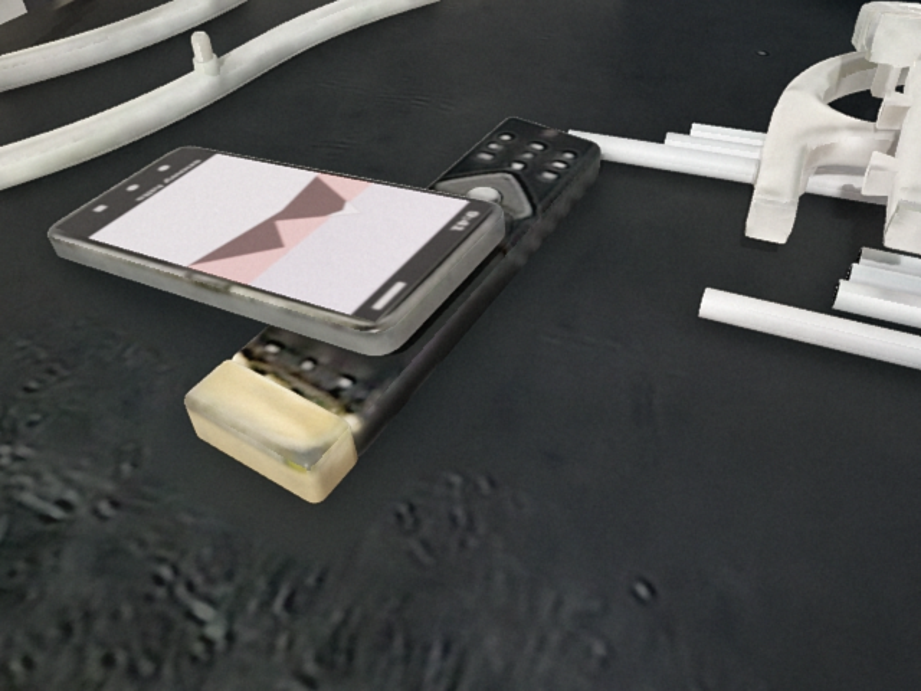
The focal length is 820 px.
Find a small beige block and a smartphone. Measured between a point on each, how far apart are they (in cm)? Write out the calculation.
Small beige block: at (302, 442), depth: about 21.4 cm
Smartphone: at (384, 271), depth: about 24.3 cm
Gap in the image plane: about 5.1 cm
Depth gap = 24.3 - 21.4 = 2.9 cm
Distance = sqrt(gap in the image plane^2 + depth gap^2) = sqrt(5.1^2 + 2.9^2) = 5.9 cm
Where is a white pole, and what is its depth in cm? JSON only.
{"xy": [656, 153], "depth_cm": 32.4}
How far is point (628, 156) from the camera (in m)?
0.327
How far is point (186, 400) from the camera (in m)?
0.227
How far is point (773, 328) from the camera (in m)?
0.255
